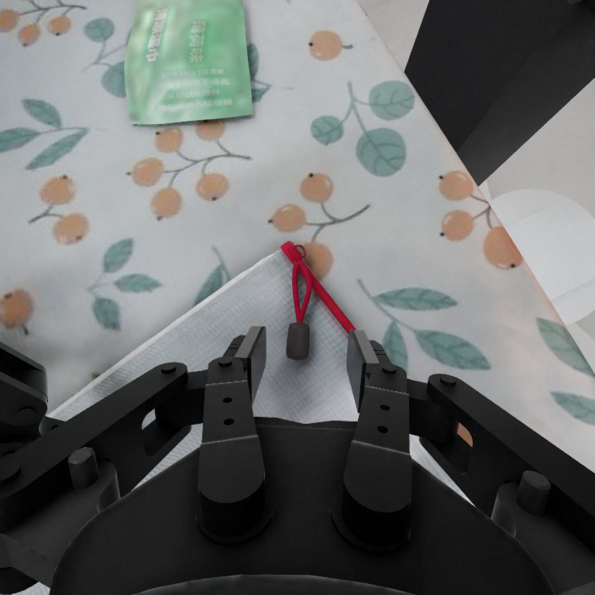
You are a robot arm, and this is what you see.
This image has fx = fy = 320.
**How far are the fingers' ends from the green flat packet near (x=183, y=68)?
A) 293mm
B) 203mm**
B

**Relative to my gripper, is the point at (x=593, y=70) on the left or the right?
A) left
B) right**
B

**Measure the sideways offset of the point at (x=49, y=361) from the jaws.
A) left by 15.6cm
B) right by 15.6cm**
A

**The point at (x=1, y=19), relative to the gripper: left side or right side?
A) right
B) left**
B

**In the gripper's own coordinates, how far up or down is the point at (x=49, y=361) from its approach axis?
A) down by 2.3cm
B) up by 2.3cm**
A

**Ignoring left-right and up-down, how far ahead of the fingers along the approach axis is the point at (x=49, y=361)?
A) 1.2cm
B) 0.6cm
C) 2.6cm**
C

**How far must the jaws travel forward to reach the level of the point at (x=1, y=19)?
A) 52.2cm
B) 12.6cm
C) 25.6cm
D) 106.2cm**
B

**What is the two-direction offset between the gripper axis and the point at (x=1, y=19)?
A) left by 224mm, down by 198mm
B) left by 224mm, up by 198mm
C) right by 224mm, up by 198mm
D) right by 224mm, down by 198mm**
B

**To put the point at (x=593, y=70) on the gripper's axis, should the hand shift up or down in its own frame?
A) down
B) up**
B

